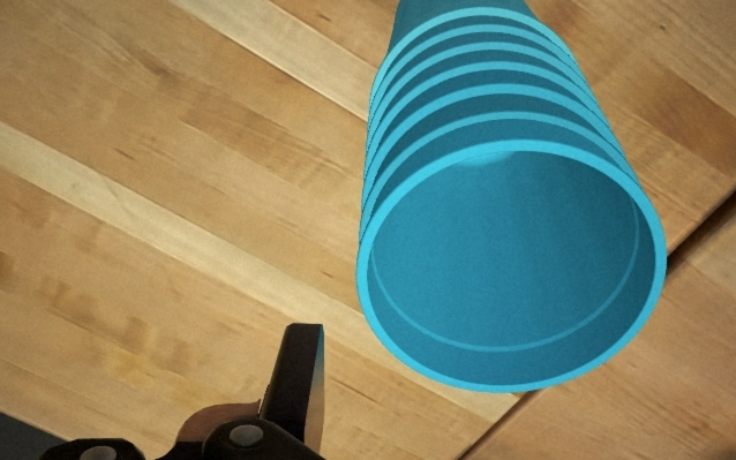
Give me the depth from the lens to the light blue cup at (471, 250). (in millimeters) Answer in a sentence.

The light blue cup at (471, 250) sits about 268 mm away.

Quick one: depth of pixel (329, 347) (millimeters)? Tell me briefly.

499 mm or so.

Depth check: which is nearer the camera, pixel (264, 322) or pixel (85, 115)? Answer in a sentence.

That would be pixel (85, 115).

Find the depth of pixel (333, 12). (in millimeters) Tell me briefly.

Approximately 390 mm.

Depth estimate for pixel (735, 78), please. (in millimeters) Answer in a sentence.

The camera is 400 mm from pixel (735, 78).

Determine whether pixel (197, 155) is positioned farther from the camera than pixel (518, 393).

no

